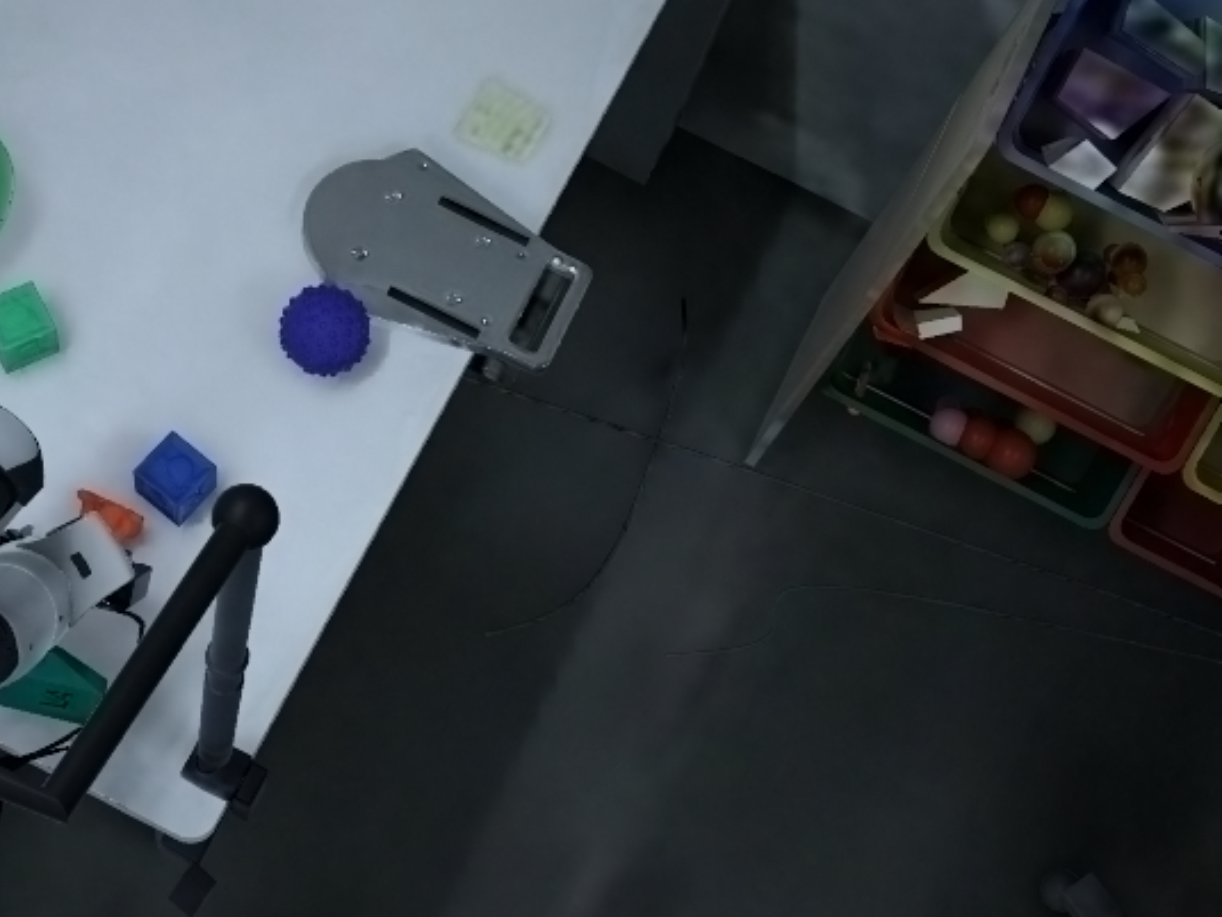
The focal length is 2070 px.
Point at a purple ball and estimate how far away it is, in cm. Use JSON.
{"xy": [322, 325], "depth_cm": 188.2}
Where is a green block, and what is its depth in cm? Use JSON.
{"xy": [3, 315], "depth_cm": 187.7}
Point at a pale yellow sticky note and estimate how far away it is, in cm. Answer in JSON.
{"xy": [507, 110], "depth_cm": 207.7}
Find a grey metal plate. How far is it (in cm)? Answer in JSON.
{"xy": [498, 306], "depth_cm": 198.3}
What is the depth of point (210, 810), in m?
1.803
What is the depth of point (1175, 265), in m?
2.304
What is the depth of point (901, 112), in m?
2.704
